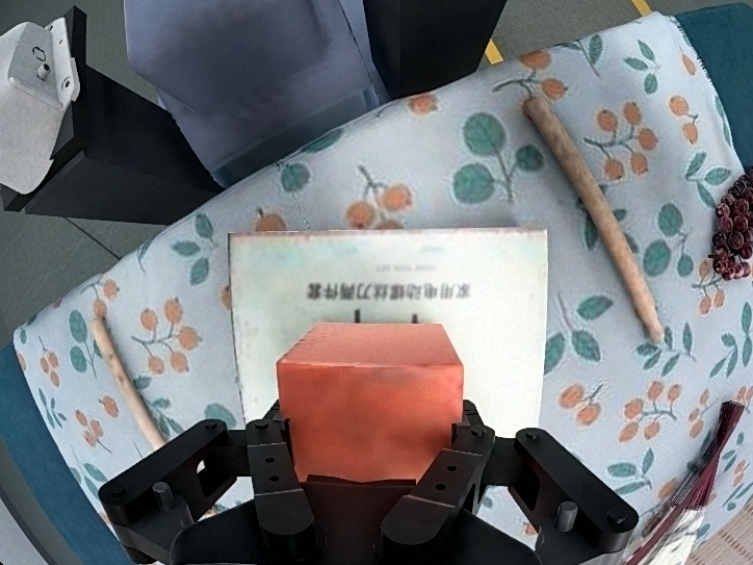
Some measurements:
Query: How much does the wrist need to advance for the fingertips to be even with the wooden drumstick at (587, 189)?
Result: 9 cm
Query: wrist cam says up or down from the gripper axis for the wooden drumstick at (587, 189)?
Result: Up
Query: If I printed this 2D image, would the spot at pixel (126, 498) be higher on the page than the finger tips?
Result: No
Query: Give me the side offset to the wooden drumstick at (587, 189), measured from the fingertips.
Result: Right by 15 cm
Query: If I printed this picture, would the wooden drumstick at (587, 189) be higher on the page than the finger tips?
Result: Yes
